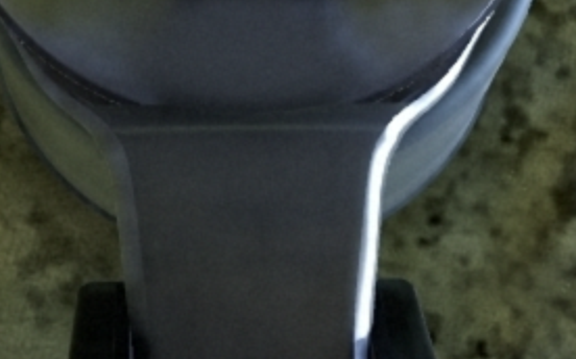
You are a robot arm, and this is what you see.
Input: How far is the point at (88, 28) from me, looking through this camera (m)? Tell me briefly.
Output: The point at (88, 28) has a depth from the camera of 0.112 m.
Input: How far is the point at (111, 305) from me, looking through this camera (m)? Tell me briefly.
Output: The point at (111, 305) has a depth from the camera of 0.123 m.
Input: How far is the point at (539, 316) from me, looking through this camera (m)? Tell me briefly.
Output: The point at (539, 316) has a depth from the camera of 0.189 m.
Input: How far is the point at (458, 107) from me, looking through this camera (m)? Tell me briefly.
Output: The point at (458, 107) has a depth from the camera of 0.146 m.
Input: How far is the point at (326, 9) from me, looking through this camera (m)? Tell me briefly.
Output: The point at (326, 9) has a depth from the camera of 0.101 m.
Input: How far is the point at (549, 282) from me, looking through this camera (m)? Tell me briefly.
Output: The point at (549, 282) has a depth from the camera of 0.190 m.
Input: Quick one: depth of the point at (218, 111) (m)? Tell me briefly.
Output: Looking through the camera, the point at (218, 111) is about 0.124 m away.
